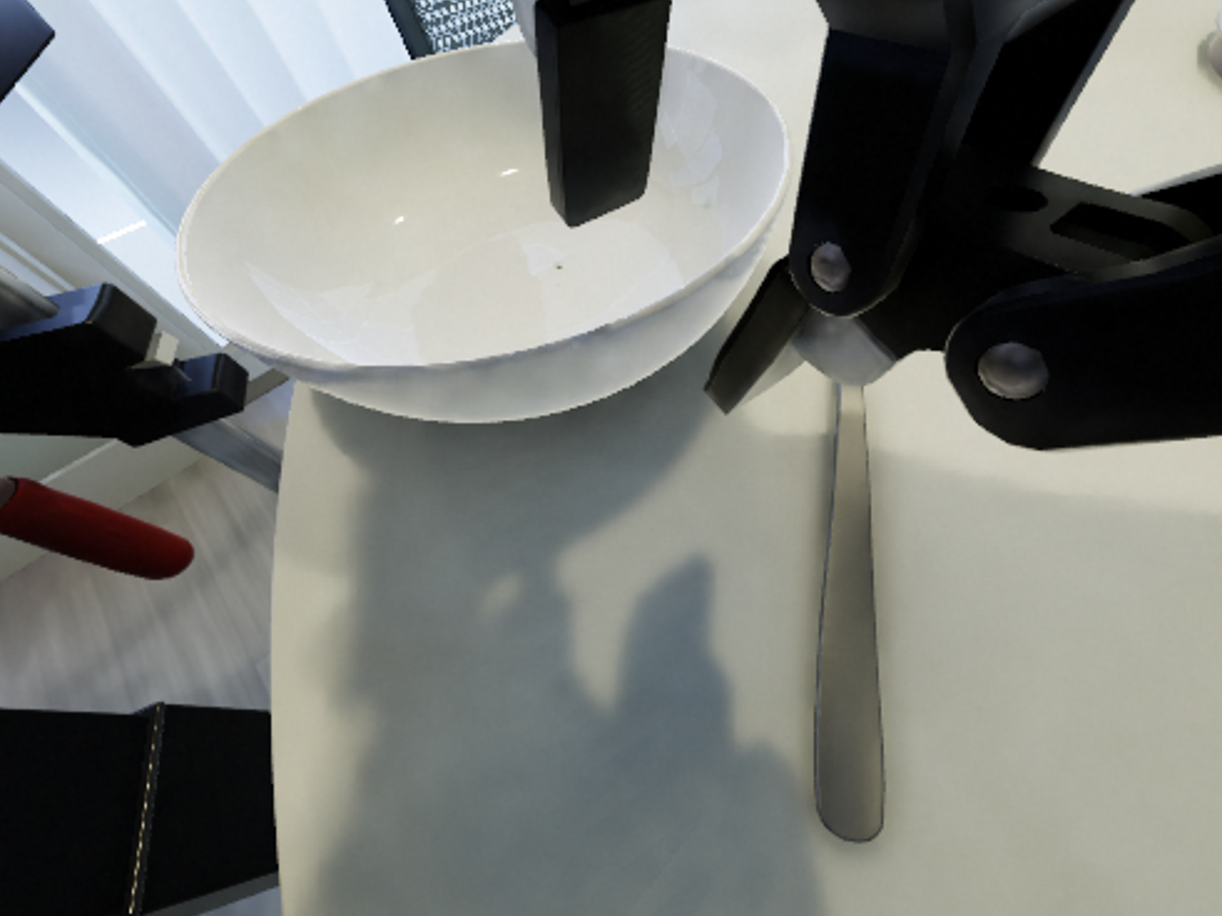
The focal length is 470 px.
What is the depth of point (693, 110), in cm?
18.1
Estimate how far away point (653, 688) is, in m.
0.11
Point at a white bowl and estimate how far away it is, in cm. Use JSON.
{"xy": [456, 265], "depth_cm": 18.9}
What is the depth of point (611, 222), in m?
0.20
